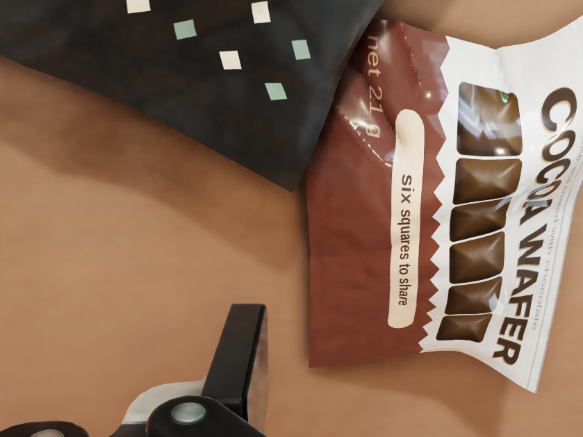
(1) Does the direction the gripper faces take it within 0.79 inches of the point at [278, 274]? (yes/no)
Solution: no
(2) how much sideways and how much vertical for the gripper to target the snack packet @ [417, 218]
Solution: Move the gripper 0.3 inches to the left and 0.5 inches up.
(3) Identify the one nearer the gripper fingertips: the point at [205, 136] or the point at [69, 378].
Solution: It would be the point at [205, 136].
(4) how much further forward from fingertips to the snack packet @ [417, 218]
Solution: It's 1.0 inches.
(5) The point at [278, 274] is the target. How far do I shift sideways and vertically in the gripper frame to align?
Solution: Aligning the claw with the point at [278, 274] in the gripper's own frame takes 1.8 inches to the left and 0.4 inches down.
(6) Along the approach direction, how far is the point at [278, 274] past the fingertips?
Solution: I'd say 1.9 inches.
